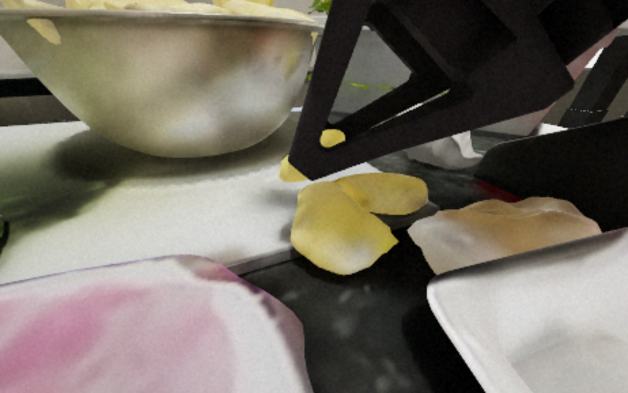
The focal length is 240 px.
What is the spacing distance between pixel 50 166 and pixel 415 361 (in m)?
0.321

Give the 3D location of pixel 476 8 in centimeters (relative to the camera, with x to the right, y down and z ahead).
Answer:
(3.9, -4.5, 5.9)

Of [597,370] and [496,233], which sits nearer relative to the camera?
[597,370]

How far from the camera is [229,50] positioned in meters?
0.153

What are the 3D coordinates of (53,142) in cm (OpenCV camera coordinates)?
(-30.9, -6.4, 26.5)

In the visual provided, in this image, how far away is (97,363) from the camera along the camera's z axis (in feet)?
0.215

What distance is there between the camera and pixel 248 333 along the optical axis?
7.6cm

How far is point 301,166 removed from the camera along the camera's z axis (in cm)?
9.8

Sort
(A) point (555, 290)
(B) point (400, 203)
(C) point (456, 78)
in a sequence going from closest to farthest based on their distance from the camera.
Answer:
(C) point (456, 78) < (A) point (555, 290) < (B) point (400, 203)

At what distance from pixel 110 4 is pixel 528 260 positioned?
0.274 metres

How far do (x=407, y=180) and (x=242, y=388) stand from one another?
0.142 meters

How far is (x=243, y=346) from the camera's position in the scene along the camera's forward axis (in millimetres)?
73

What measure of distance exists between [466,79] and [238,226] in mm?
129

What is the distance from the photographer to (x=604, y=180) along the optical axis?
15.4 cm

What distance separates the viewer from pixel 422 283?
0.126 metres

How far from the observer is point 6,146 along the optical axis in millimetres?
249

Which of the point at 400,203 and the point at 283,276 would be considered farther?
the point at 400,203
